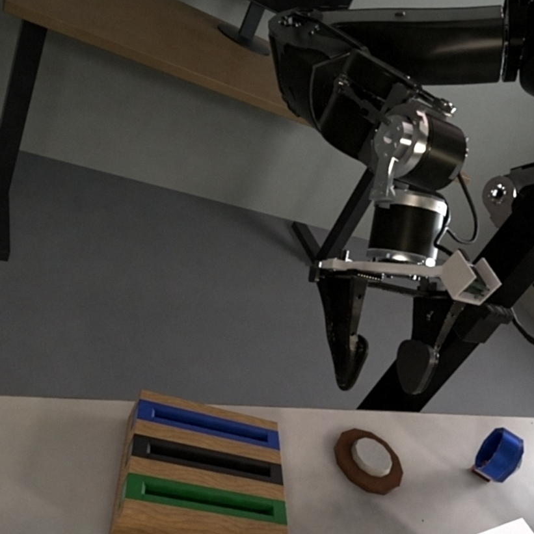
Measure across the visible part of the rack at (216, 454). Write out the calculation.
Real size ≈ 14.0 cm
Opposite edges: (120, 464), (284, 492)
Size in the image = √((284 - 120)² + (492 - 464)²) = 166 px
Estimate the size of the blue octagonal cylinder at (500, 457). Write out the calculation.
Real size ≈ 5.8 cm
Opposite edges: (481, 445), (518, 469)
Size in the image = √((518 - 481)² + (469 - 445)²) = 44 px
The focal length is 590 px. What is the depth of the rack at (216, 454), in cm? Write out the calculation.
Depth = focal length · real size / size in the image = 590 · 14.0 / 166 = 49.8 cm
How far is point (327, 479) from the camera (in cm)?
61.6
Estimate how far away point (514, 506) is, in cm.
73.7
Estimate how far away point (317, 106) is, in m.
0.552
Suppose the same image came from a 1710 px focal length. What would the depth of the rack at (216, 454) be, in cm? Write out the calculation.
Depth = focal length · real size / size in the image = 1710 · 14.0 / 166 = 144.2 cm
